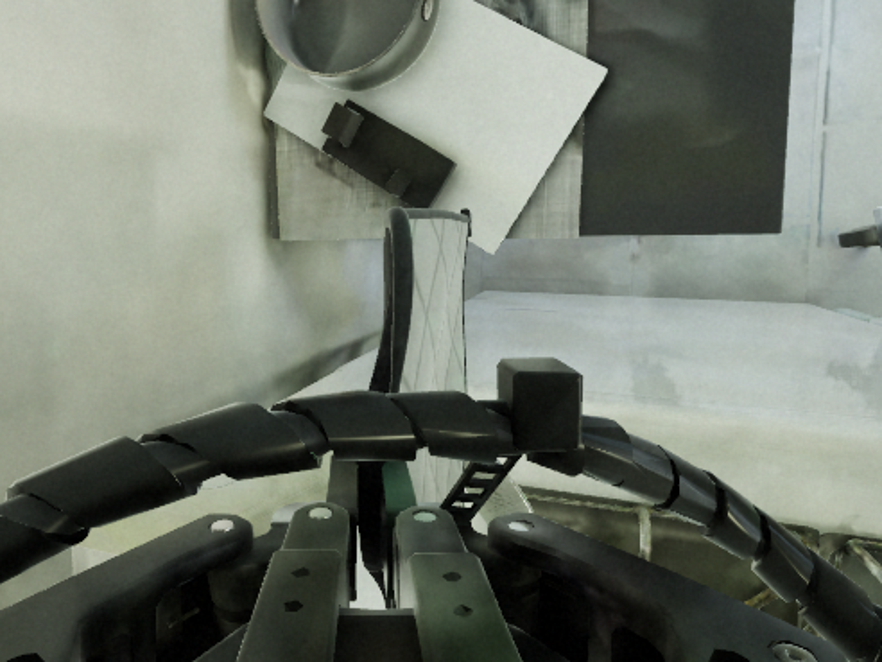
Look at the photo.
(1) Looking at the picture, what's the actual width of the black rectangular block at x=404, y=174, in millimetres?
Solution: 58 millimetres
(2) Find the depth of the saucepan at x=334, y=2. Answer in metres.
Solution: 0.663 metres
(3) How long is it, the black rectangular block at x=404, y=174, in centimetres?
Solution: 13.4 centimetres
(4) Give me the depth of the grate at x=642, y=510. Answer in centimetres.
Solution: 46.0 centimetres
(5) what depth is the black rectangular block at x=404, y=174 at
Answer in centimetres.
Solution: 63.8 centimetres
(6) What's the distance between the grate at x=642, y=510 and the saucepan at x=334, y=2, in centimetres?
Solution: 55.8 centimetres
